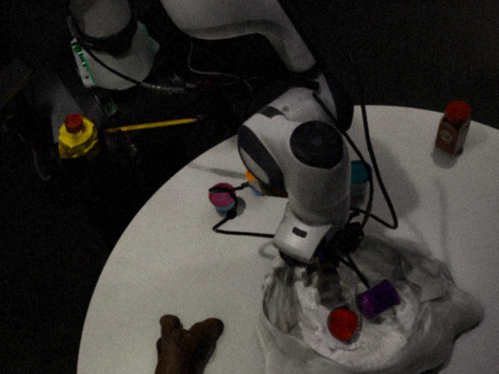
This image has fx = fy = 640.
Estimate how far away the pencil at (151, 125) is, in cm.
135.0
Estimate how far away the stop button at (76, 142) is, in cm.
132.9
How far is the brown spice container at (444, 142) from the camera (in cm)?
121.6
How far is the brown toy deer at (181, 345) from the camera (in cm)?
107.7
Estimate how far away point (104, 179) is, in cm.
128.4
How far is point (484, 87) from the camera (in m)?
2.225
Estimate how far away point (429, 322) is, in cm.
96.5
